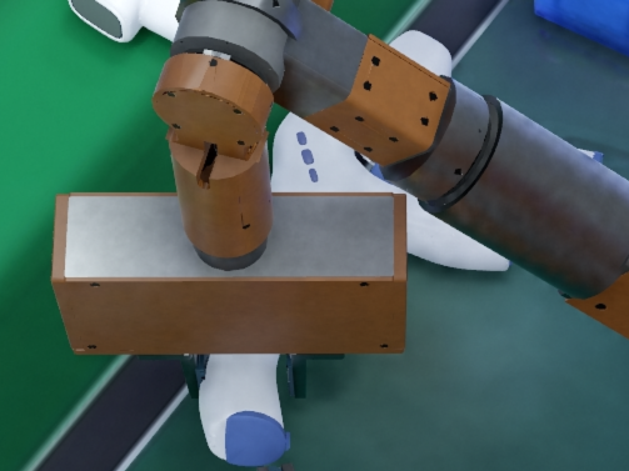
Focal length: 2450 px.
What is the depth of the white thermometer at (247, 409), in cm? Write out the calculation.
Real size ≈ 3.9 cm
Edge pixels: (200, 412), (279, 408)
Apparent size = √((279 - 200)² + (412 - 408)²) = 79 px
Distance = focal length · real size / apparent size = 2450 · 3.9 / 79 = 120.9 cm
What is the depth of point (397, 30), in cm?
150.3
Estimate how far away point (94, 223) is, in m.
1.093
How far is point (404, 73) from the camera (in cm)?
101.1
